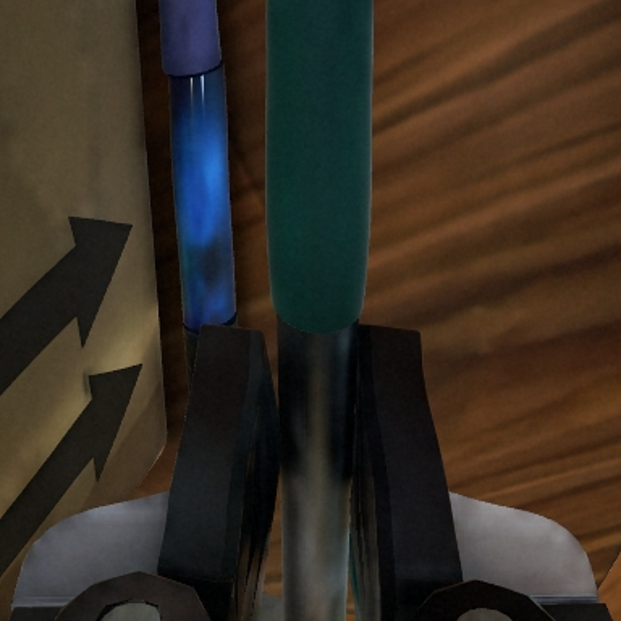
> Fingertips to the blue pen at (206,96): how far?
7.8 cm
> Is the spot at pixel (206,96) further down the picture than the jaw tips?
no
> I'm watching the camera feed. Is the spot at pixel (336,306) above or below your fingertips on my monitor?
above
